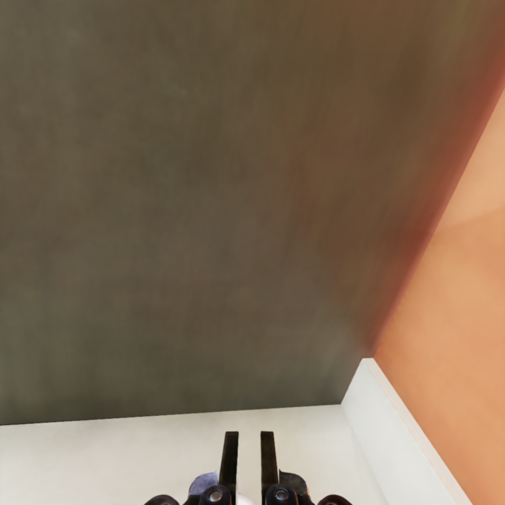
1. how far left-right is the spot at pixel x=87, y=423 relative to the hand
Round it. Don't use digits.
left twenty-one centimetres
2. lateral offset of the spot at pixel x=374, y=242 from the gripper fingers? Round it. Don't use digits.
right fourteen centimetres
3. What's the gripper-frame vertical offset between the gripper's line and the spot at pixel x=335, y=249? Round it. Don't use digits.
up ten centimetres
